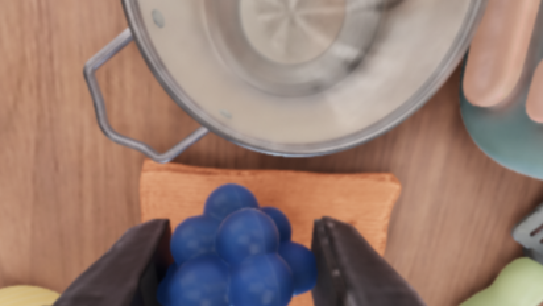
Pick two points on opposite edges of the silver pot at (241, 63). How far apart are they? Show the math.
True size ≈ 10.2 cm
Edges: (100, 50), (466, 50)
Size in pixels = 466 - 100 = 366 px
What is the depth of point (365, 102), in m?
0.094
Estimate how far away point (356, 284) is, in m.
0.062
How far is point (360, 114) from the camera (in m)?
0.091
